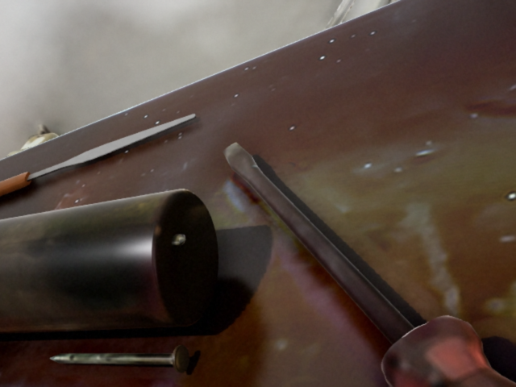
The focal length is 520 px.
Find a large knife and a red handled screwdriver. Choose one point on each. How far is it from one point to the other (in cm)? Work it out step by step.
Large knife: pixel (131, 249), depth ≈ 10.3 cm
Red handled screwdriver: pixel (465, 365), depth ≈ 7.3 cm
Difference in the image plane ≈ 5.3 cm
Depth difference = 10.3 - 7.3 = 3.0 cm
Distance = sqrt(difference in the image plane^2 + depth difference^2) = sqrt(5.3^2 + 3.0^2) = 6.1 cm
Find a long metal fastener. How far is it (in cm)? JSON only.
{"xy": [176, 359], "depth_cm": 10.7}
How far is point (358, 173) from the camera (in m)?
0.135
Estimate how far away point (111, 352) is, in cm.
12.3
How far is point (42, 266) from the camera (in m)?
0.113
